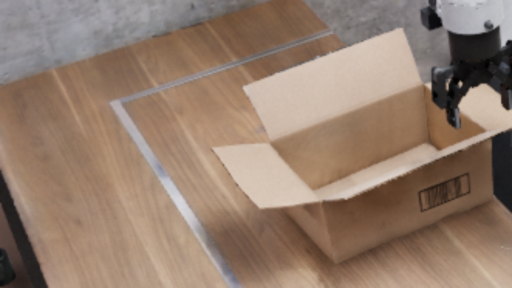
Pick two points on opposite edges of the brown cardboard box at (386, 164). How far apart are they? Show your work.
True span ≈ 35.0 cm
Edges: (339, 48), (413, 230)
Apparent span = √((413 − 339)² + (230 − 48)²) = 196 px
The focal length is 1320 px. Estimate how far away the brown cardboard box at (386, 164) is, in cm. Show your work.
Distance from the camera = focal length × true span / apparent span = 1320 × 35.0 / 196 = 235.7 cm
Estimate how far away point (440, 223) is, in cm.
220.8
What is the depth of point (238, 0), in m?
2.920
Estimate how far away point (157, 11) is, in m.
2.854
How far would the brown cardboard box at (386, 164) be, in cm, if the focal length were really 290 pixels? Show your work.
Distance from the camera = focal length × true span / apparent span = 290 × 35.0 / 196 = 51.8 cm
